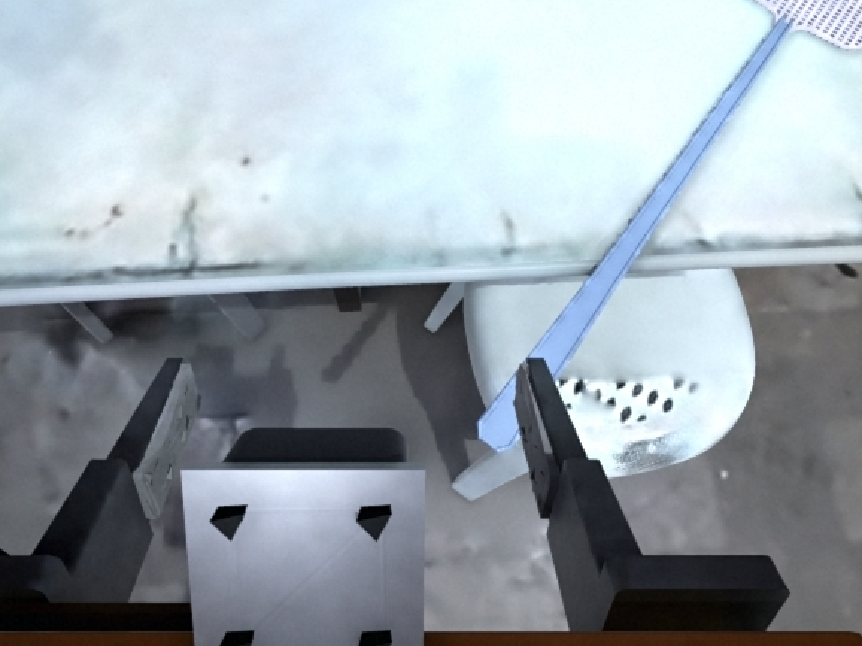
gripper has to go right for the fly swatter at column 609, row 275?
yep
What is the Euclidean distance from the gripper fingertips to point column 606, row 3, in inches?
14.3
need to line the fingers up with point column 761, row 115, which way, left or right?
right
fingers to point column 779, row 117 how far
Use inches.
14.3
